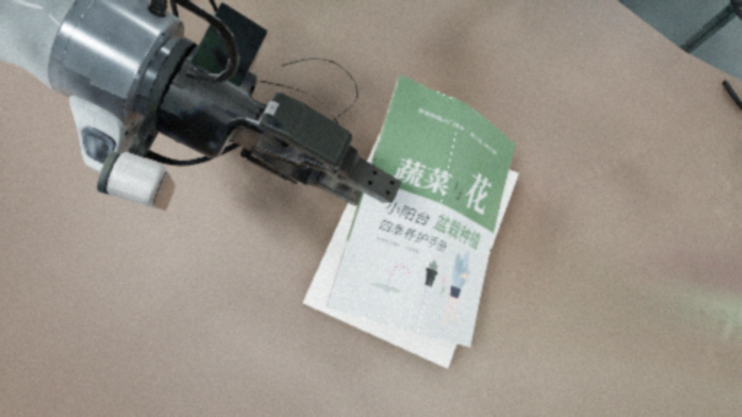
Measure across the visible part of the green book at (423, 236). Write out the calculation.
True size ≈ 23.6 cm
Opposite edges: (397, 327), (463, 103)
Size in pixels = √((463 - 397)² + (327 - 103)²) = 234 px
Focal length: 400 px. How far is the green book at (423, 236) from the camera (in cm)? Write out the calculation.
Depth = focal length × true size / size in pixels = 400 × 23.6 / 234 = 40.3 cm
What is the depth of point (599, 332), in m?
0.46
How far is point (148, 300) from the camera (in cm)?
48.2
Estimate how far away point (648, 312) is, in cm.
46.6
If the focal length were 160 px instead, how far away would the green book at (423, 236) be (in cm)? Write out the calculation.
Depth = focal length × true size / size in pixels = 160 × 23.6 / 234 = 16.1 cm
